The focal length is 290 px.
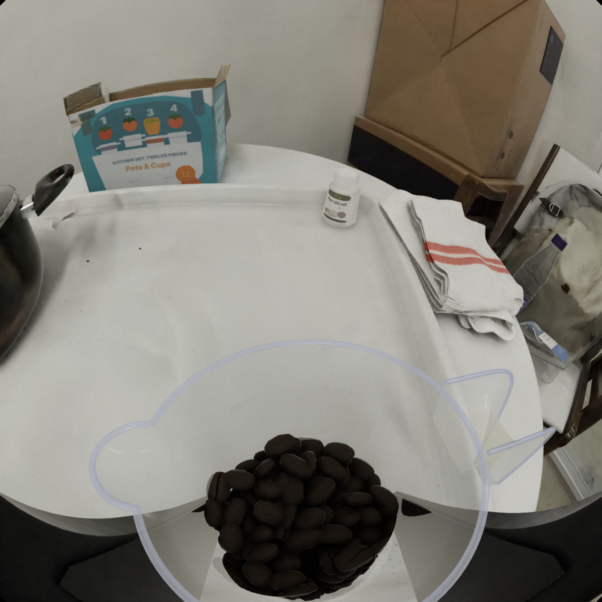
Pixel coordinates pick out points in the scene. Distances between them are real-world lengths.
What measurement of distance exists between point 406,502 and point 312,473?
3.8 centimetres

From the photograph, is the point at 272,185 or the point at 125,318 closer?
the point at 125,318

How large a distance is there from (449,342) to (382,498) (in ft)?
0.682

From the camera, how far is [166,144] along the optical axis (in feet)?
1.155

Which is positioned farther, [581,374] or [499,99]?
[499,99]

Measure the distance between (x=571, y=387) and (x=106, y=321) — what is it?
2.578ft

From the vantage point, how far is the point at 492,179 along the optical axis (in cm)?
63.4

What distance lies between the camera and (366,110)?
2.873ft

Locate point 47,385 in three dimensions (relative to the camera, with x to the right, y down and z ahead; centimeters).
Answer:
(-21.8, 7.3, 17.6)

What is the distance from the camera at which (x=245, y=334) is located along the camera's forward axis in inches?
9.41

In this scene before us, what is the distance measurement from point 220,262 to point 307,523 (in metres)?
0.263

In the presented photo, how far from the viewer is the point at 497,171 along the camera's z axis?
63.0cm

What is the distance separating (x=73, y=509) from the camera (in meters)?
0.119

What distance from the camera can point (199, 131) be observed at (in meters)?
0.349

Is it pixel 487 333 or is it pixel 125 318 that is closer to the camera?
pixel 125 318

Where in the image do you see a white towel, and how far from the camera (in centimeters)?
(462, 278), 25.6 centimeters

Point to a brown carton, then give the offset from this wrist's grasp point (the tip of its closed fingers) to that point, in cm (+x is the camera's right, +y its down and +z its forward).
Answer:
(488,61), offset (46.4, -67.8, 33.5)

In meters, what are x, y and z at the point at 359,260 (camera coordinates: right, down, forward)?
(0.066, -0.045, 0.319)

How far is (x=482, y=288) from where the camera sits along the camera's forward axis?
0.812ft
